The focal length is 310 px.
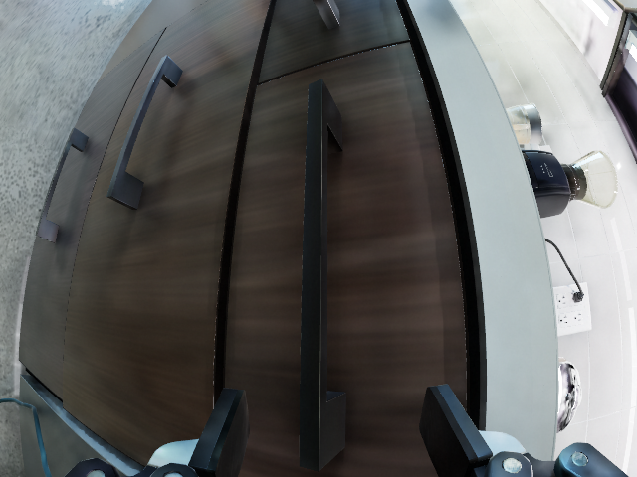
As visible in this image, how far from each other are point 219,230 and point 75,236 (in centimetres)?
31.5

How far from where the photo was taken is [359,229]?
0.187 metres

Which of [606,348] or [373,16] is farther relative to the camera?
[606,348]

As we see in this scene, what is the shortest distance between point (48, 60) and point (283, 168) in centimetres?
87.5

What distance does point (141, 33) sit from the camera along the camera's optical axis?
61.2 cm

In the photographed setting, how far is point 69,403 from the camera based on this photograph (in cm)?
26.2

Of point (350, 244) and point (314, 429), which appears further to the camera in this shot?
point (350, 244)

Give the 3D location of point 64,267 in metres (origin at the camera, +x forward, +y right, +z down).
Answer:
(0.355, -0.381, 0.044)

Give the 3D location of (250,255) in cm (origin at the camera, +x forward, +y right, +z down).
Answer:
(21.3, -4.8, 1.2)

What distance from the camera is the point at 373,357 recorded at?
0.159m

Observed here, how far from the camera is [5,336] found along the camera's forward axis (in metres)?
0.405

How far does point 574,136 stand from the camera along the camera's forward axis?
0.651 m

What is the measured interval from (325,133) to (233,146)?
4.39 inches

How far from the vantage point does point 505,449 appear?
0.193ft

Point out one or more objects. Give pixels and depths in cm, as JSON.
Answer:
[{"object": "drawer", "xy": [46, 301], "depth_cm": 36.4}, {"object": "teal cord", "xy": [38, 435], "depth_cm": 22.7}]

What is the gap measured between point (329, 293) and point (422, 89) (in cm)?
15.9

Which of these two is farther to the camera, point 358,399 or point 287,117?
point 287,117

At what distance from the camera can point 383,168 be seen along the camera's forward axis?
0.634ft
